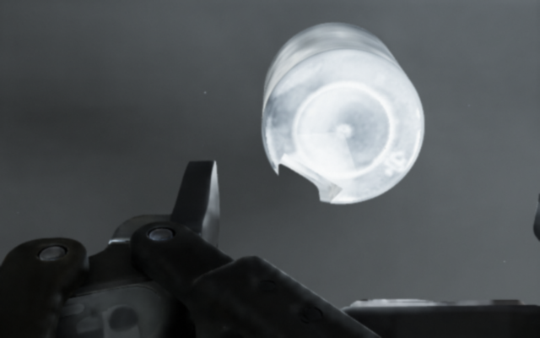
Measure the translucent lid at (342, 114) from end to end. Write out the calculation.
Actual size ≈ 7.1 cm
Endpoints: (342, 23), (342, 203)
Apparent size = 203 − 23 = 180 px
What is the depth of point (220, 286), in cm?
9.1
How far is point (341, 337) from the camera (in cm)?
8.0
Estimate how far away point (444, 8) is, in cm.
24.4
